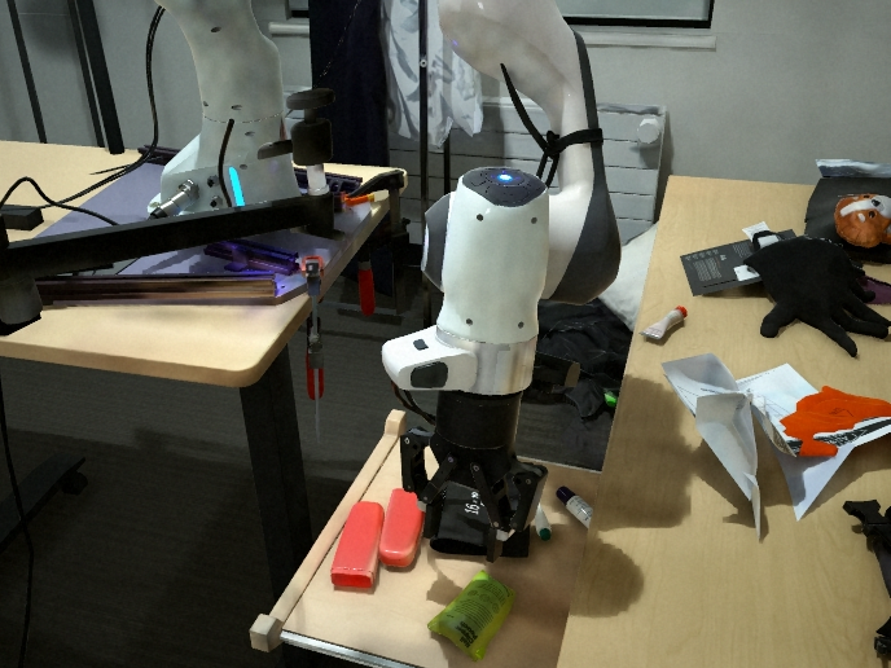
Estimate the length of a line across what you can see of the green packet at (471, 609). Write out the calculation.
Actual size: about 5.0 cm
Endpoints: (455, 598), (498, 629)
Apparent size = sqrt((498 - 455)^2 + (629 - 598)^2) = 53 px
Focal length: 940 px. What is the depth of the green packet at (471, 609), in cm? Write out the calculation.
Distance from the camera = focal length * actual size / apparent size = 940 * 5.0 / 53 = 88.7 cm
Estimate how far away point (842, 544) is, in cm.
86.5
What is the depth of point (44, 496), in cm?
206.3
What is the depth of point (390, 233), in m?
1.522
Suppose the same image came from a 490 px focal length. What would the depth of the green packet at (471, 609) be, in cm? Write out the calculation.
Distance from the camera = focal length * actual size / apparent size = 490 * 5.0 / 53 = 46.2 cm
